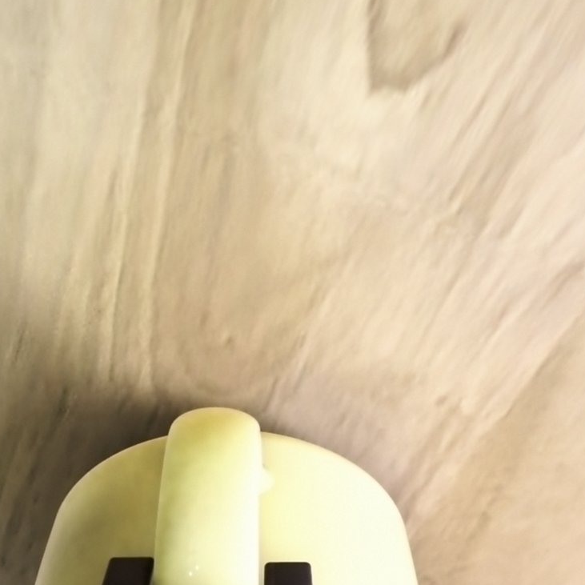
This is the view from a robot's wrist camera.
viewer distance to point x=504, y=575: 9 inches
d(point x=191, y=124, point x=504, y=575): 6 inches
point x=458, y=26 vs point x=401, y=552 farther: point x=401, y=552
